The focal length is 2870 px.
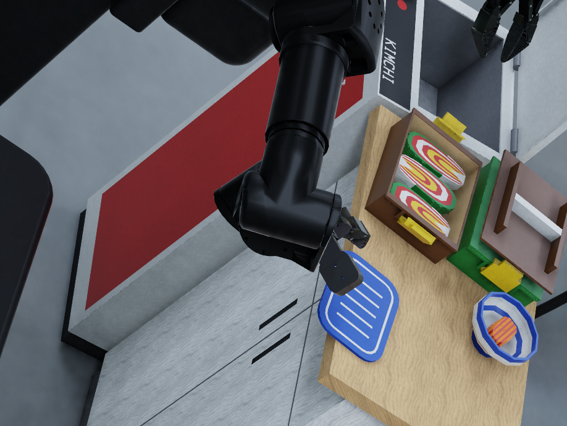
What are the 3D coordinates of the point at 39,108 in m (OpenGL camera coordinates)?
(-0.461, 0.197, -5.435)

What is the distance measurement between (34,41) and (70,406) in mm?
1093

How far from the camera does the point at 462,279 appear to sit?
450.5cm

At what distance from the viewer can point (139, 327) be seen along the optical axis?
5.13 metres

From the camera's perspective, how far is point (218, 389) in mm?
4654

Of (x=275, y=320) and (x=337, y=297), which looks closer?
(x=337, y=297)

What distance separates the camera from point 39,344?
5.15 meters

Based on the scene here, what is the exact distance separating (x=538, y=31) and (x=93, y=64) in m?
1.09

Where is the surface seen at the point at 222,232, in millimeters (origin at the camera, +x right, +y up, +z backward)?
(-105, -34, -4896)

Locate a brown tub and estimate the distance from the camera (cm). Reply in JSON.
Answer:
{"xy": [428, 244], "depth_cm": 445.3}

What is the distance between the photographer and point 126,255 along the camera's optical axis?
5.09 metres

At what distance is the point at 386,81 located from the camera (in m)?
4.62

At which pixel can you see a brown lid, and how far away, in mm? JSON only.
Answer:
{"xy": [526, 234], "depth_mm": 4513}

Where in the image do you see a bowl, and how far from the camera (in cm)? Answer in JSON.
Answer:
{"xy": [482, 321], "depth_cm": 439.1}

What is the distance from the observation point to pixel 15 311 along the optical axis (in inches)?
185.99

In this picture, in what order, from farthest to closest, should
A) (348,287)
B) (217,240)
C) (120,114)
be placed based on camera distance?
(120,114)
(217,240)
(348,287)

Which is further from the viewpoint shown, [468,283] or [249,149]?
[249,149]

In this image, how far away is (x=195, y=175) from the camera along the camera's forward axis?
5008 millimetres

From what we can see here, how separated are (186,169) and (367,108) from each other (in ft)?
1.76

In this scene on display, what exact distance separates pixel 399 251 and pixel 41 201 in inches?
28.96
